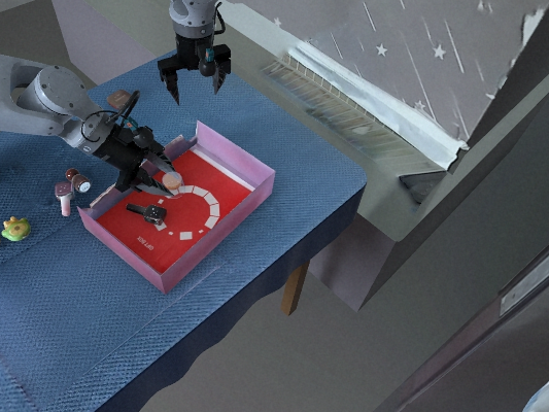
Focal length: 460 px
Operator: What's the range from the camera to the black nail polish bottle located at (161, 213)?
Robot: 36.1 inches
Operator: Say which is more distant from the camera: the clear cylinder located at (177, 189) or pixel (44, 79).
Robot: The clear cylinder located at (177, 189)
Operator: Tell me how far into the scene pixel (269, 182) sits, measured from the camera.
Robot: 37.7 inches
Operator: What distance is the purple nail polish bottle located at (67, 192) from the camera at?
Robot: 36.9 inches
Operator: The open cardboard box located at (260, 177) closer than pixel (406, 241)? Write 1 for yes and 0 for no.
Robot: 1
